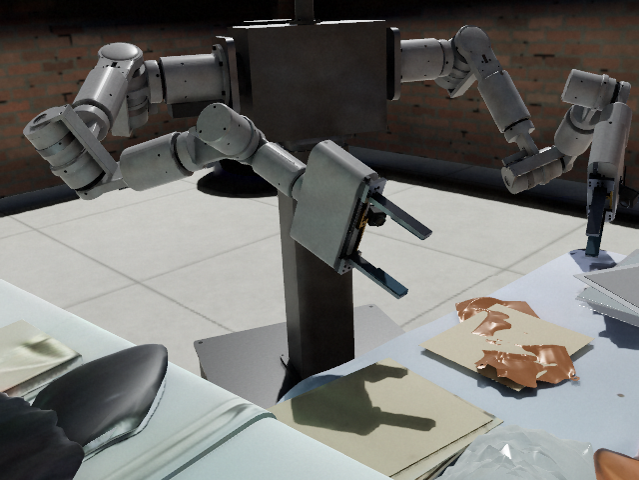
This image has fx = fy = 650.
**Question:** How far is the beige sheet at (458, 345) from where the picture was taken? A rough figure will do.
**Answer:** 92 cm

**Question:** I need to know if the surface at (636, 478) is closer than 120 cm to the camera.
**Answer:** Yes

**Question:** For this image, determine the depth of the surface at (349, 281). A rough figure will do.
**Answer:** 154 cm

